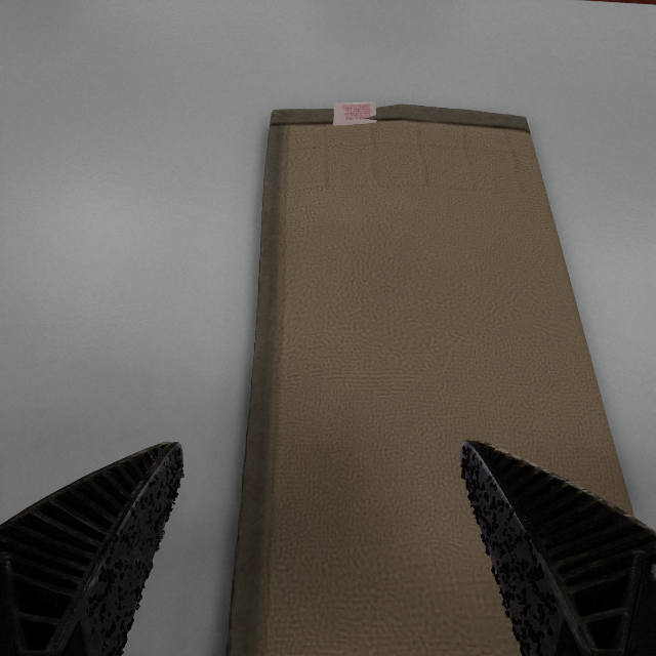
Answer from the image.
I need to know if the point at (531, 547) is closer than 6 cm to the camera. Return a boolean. false
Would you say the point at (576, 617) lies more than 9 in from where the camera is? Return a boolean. false
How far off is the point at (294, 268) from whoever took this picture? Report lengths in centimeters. 32 cm
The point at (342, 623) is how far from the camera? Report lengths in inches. 9 in
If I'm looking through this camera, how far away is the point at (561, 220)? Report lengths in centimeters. 35 cm
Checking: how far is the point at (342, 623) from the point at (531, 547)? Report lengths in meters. 0.13 m
